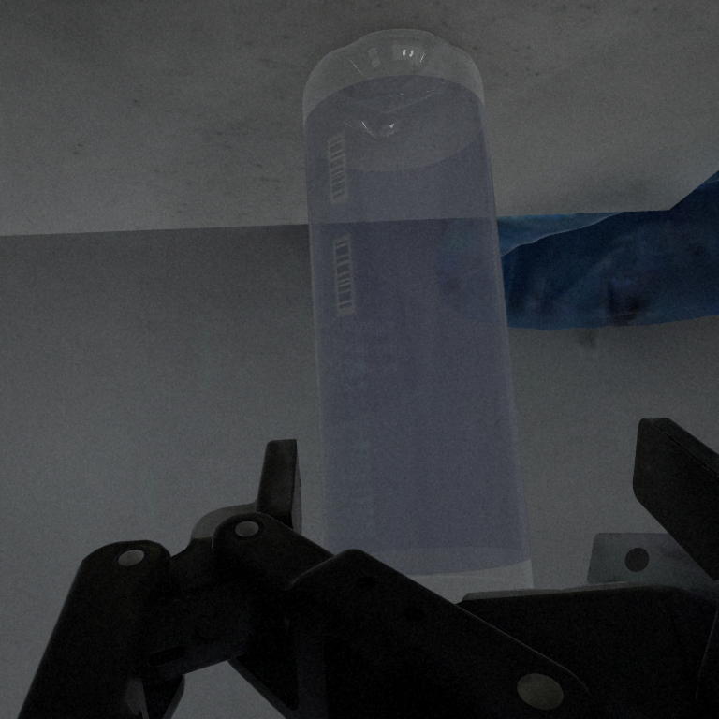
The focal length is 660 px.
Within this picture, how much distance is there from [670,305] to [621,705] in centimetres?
93.2

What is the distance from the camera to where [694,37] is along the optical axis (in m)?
0.26

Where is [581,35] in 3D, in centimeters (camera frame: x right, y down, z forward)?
(8.5, -12.4, 25.0)

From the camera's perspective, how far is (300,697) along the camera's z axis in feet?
0.33

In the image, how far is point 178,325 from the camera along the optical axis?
0.66 metres

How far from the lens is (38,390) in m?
0.55

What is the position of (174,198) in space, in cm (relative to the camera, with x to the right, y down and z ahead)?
(-10.4, -9.1, 37.0)

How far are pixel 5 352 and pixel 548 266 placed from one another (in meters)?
0.67

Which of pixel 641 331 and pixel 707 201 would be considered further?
pixel 641 331

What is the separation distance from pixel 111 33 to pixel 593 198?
290 millimetres

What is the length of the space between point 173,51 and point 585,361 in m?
0.90

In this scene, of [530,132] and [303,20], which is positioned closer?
[303,20]

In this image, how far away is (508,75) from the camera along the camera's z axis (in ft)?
0.89

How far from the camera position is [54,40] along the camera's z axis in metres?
0.23

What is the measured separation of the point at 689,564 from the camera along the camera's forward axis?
30.6cm

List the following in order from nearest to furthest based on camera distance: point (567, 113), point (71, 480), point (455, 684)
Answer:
point (455, 684), point (567, 113), point (71, 480)

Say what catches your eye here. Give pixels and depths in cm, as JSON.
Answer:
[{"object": "clear water bottle", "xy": [421, 336], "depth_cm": 21.1}]

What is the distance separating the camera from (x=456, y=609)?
0.09 m
